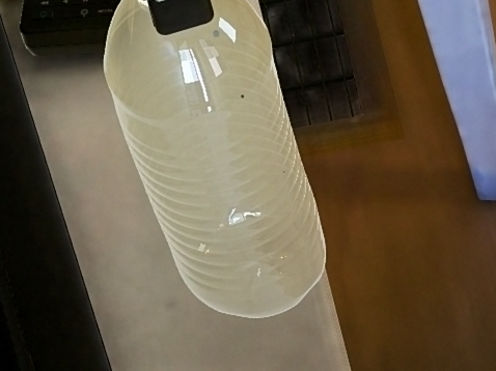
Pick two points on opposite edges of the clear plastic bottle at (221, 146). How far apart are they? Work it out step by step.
Actual size ≈ 6.2 cm
Edge pixels: (138, 169), (291, 127)
Apparent size = √((291 - 138)² + (169 - 127)²) = 159 px
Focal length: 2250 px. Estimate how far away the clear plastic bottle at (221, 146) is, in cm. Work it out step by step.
Depth = focal length · actual size / apparent size = 2250 · 6.2 / 159 = 87.7 cm
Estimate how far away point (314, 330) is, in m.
0.988
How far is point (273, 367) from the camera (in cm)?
98.0
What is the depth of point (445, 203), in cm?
180.2
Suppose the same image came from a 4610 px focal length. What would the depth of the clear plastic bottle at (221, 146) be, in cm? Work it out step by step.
Depth = focal length · actual size / apparent size = 4610 · 6.2 / 159 = 179.8 cm
